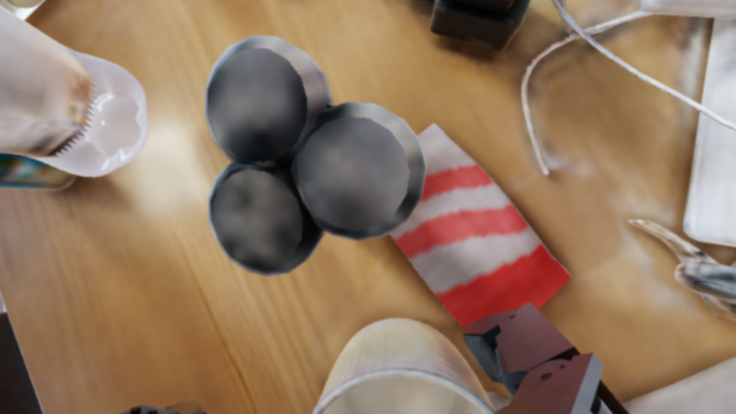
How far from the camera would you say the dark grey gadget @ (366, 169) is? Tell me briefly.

0.065m, roughly.

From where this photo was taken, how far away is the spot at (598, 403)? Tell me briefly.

The camera is 0.079m from the spot at (598, 403).

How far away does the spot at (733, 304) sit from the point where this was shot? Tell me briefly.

Around 0.192m.

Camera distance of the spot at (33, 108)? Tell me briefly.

0.116m from the camera.

